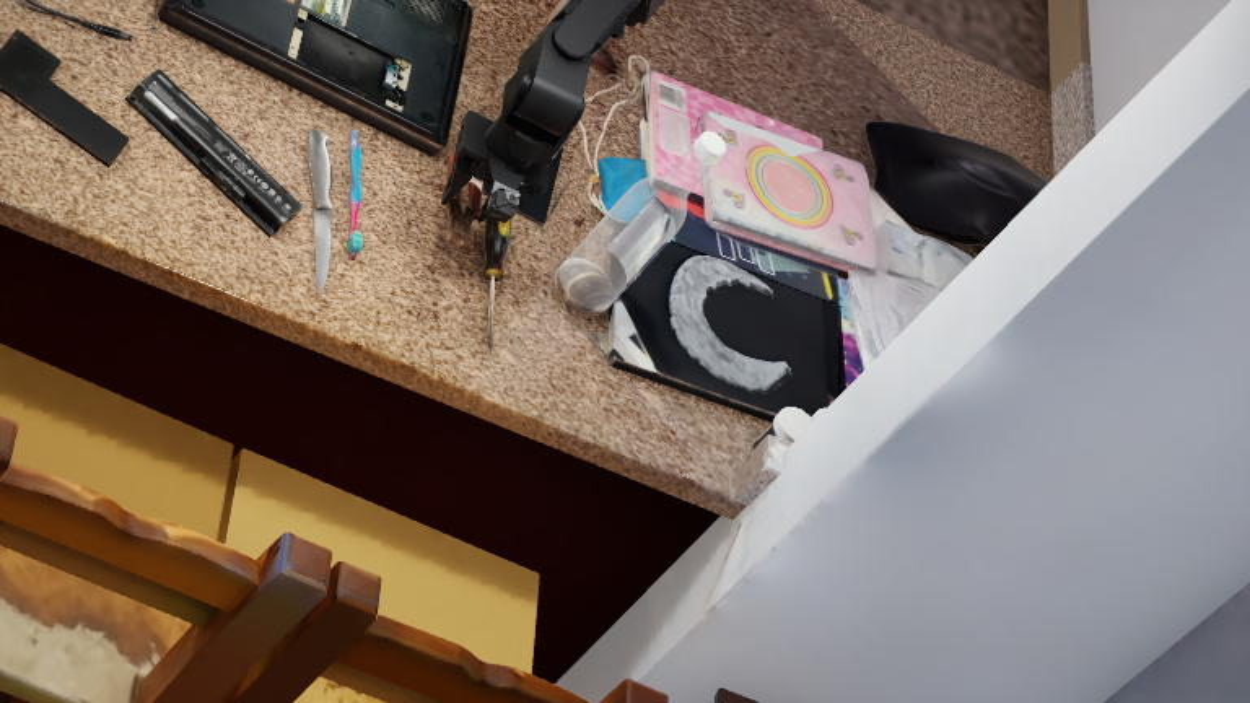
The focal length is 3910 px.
The span of the clear bottle at (590, 290) from edge to edge is 0.07 m.
The z-distance from the camera to the black laptop battery at (179, 108) is 4.08 m.
The 3D distance between the notebook at (725, 248) and the black laptop battery at (179, 108) comes to 0.68 m.
